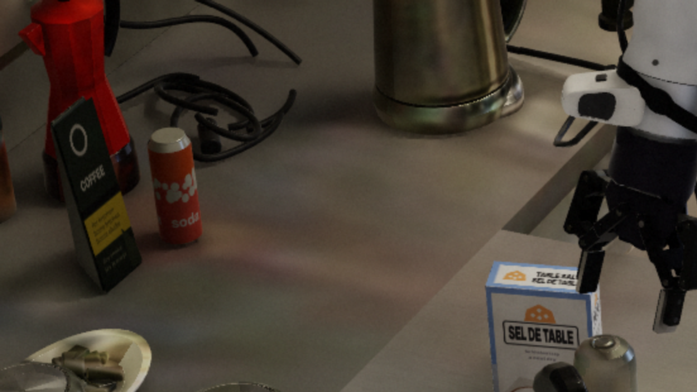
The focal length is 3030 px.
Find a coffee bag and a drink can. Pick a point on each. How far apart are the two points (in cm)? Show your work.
Coffee bag: at (78, 172), depth ≈ 308.2 cm
Drink can: at (176, 165), depth ≈ 315.4 cm
Difference in the image plane ≈ 9.4 cm
Depth difference = 315.4 - 308.2 = 7.2 cm
Straight-line distance = sqrt(difference in the image plane^2 + depth difference^2) = sqrt(9.4^2 + 7.2^2) = 11.8 cm
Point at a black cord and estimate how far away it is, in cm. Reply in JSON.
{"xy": [575, 61], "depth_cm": 344.8}
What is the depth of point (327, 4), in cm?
369.0
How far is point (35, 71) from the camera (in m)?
3.440
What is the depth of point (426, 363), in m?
2.963
